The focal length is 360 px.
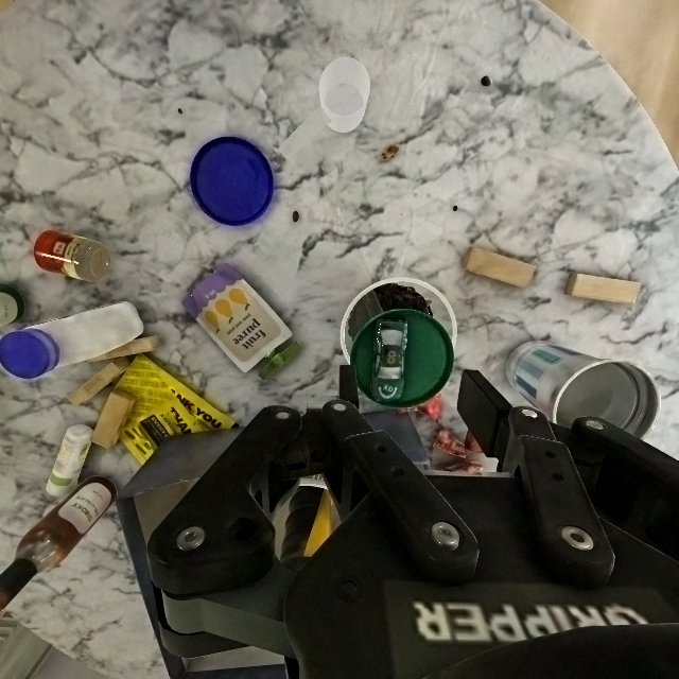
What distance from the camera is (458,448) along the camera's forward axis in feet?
1.469

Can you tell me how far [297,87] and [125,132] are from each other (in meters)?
0.184

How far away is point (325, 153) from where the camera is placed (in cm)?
37.7

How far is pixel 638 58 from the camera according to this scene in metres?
1.004

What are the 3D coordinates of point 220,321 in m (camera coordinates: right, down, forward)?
(-0.132, -0.019, 0.394)

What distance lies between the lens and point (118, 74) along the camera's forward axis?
1.170 feet

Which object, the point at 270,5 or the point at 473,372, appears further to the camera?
the point at 270,5

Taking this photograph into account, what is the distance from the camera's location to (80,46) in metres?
0.350

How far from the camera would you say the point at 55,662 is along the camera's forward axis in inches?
40.72

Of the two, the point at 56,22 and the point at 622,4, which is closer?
the point at 56,22

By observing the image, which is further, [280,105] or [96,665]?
[96,665]

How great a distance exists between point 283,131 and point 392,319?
0.241m

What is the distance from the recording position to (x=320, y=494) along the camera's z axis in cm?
35.7

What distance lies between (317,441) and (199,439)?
1.208 feet

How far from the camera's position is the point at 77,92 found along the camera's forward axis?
1.182 ft

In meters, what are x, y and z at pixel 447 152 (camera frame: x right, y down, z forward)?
(0.114, -0.199, 0.378)

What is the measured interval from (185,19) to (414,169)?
0.266m

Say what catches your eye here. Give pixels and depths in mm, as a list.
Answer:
- blue lid (226, 192): 381 mm
- small jar (63, 257): 357 mm
- dark green toy car (392, 385): 296 mm
- brown sauce bottle (81, 515): 413 mm
- white bottle (120, 319): 364 mm
- yellow packet (134, 434): 454 mm
